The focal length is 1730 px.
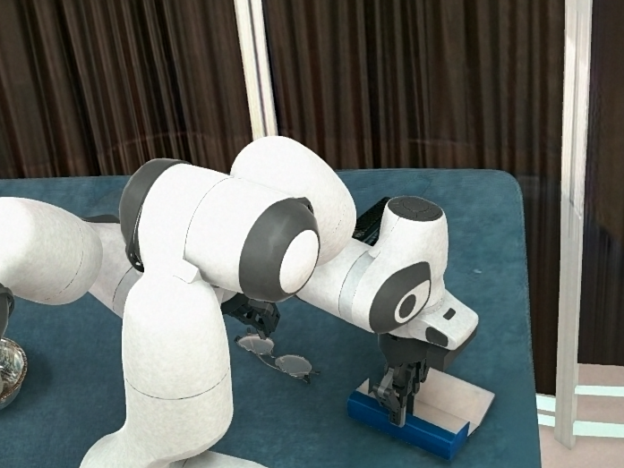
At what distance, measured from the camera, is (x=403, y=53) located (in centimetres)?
273.8

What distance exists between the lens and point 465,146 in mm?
2844

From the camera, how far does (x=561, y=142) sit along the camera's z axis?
2.781 meters

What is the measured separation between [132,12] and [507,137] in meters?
0.635

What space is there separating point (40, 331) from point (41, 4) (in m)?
0.503

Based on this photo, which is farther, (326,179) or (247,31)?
(247,31)

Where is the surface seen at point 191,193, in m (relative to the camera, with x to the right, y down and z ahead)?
(-0.121, -0.040, 1.733)

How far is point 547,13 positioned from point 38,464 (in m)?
1.003

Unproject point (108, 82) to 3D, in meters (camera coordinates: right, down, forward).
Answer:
(-0.327, -0.244, 2.789)

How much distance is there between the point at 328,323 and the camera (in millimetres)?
2534

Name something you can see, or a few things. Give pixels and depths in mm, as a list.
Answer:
- round metal frame glasses (288, 365): 2457 mm

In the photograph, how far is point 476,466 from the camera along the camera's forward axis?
7.655ft

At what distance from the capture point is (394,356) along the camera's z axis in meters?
2.227

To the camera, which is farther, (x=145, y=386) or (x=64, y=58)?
(x=64, y=58)

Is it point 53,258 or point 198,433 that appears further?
point 53,258

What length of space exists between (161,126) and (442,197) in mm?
504

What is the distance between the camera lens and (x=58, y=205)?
2.754m

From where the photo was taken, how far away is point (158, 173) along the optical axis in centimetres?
176.3
